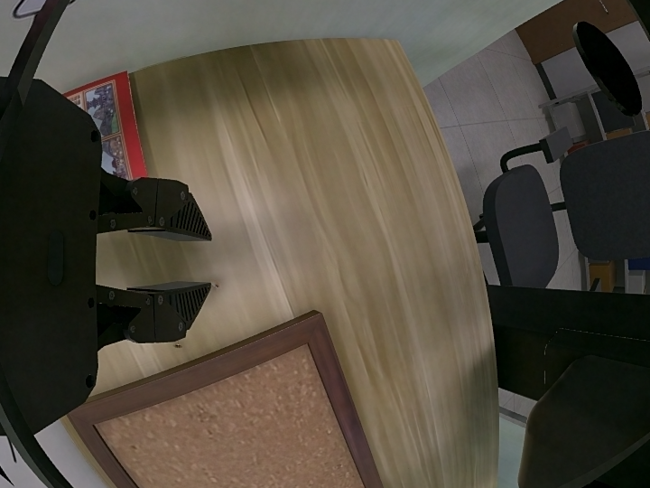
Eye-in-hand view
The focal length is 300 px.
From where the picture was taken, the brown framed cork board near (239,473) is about 26.7 cm away.
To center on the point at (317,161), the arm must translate right.
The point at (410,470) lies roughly 43.7 cm from the fingertips.
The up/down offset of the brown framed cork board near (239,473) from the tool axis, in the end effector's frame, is 23.6 cm down.
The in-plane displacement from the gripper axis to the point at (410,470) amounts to 23.4 cm right and 32.3 cm down.
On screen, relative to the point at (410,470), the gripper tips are higher.
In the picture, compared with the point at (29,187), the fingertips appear lower.
